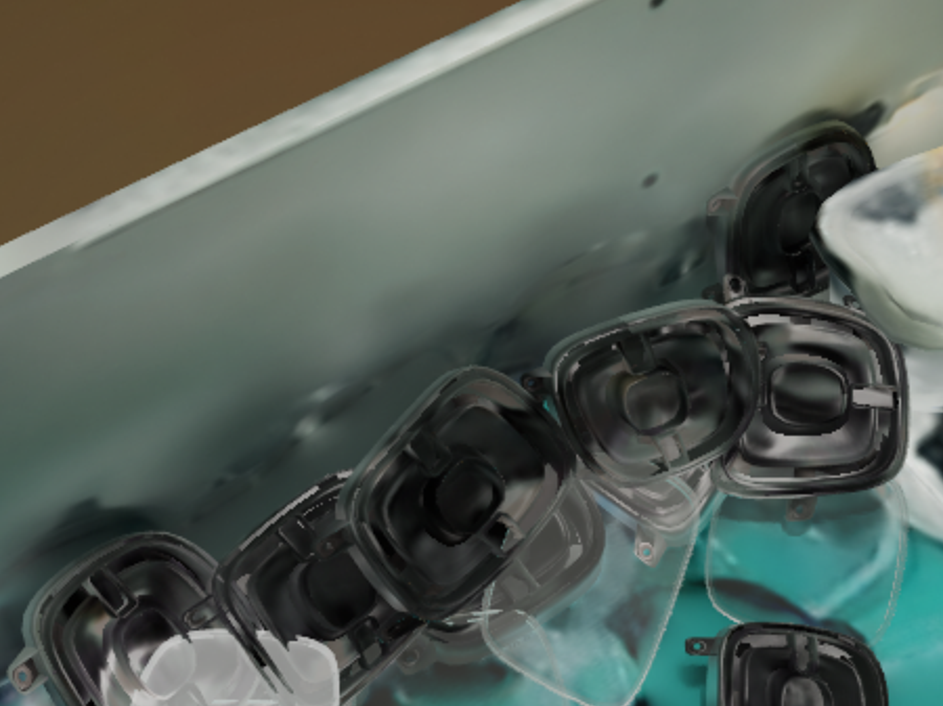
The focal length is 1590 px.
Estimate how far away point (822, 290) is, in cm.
107.9
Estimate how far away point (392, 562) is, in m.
0.909
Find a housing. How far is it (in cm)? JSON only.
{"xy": [690, 392], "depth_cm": 97.3}
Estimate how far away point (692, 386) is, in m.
0.972
